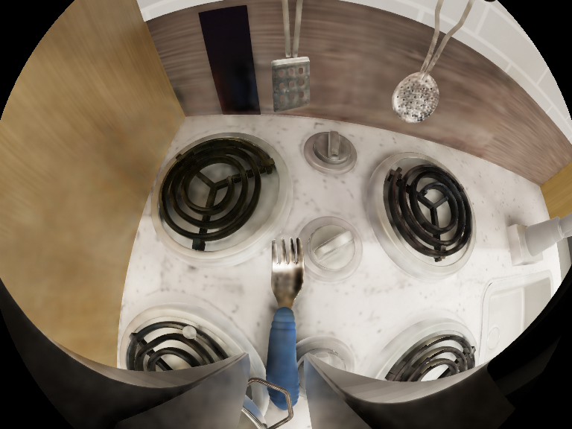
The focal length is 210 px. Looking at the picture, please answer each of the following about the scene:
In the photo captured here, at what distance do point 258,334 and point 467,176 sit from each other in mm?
291

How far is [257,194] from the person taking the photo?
0.157 m

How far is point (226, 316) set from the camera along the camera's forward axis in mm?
139

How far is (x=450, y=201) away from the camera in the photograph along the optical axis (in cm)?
16.0

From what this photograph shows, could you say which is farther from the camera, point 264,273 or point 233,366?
point 264,273

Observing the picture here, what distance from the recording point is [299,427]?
10.1 cm

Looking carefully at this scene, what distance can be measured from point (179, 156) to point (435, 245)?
0.809 ft

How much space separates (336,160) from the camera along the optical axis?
0.589 feet

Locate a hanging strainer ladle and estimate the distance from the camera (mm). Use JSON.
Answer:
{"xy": [409, 114], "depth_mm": 142}

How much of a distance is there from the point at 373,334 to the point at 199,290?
0.140 meters

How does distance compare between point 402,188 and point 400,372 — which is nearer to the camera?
point 400,372

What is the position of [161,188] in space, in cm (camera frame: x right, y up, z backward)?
(-11.0, 2.3, -16.0)

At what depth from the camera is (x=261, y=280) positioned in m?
0.150

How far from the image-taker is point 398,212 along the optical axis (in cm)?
15.1

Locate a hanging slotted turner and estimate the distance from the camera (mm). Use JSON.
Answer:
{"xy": [291, 62], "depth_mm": 118}

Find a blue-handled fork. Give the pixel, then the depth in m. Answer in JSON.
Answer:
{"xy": [278, 373], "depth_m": 0.107}

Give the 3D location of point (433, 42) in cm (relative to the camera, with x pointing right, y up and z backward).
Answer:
(10.2, 11.8, -8.1)

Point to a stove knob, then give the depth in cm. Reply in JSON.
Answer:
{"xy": [325, 252], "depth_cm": 13.8}

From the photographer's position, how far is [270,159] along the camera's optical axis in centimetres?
17.2

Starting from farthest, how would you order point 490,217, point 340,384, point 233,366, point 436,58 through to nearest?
point 490,217
point 436,58
point 233,366
point 340,384

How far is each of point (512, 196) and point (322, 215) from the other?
0.323 m
